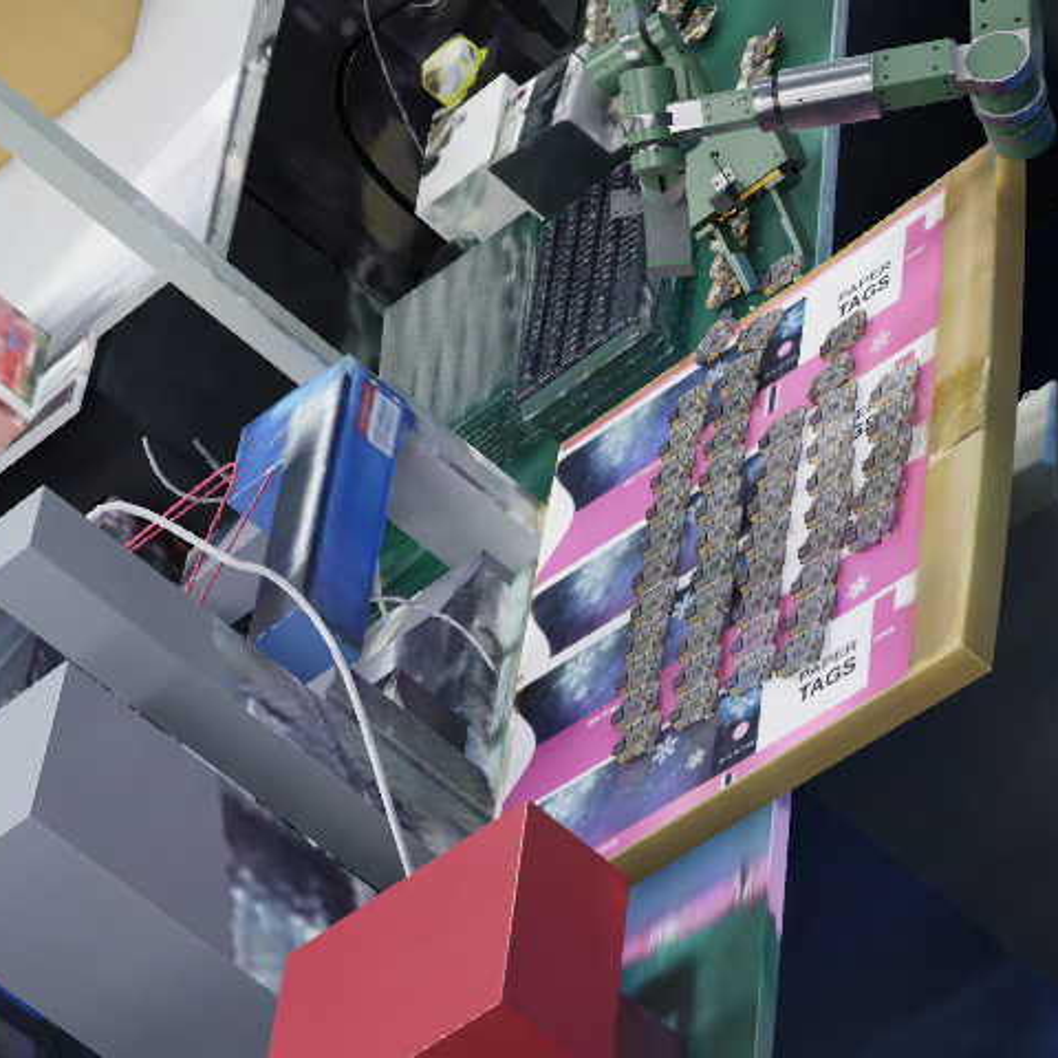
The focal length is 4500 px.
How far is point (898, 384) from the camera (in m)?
4.276
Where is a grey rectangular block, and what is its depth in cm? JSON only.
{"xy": [142, 631], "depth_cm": 419.9}
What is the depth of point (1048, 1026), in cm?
498.1
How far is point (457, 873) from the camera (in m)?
3.801
